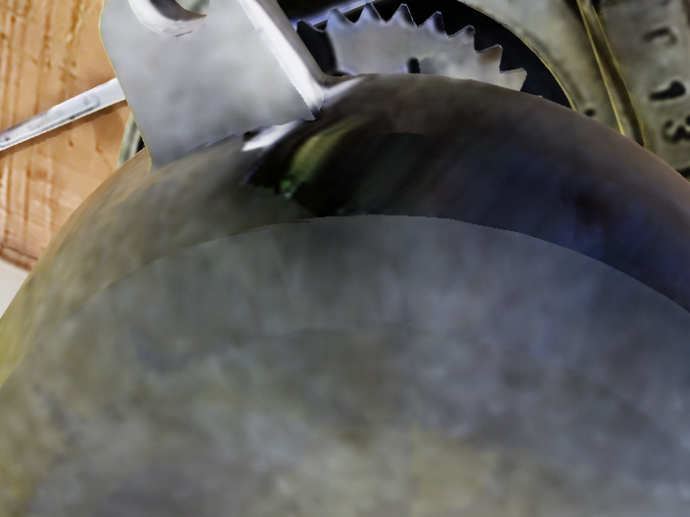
Is the small combination wrench seen at (47, 117) inside 35 centimeters of the manipulator's finger tips?
yes
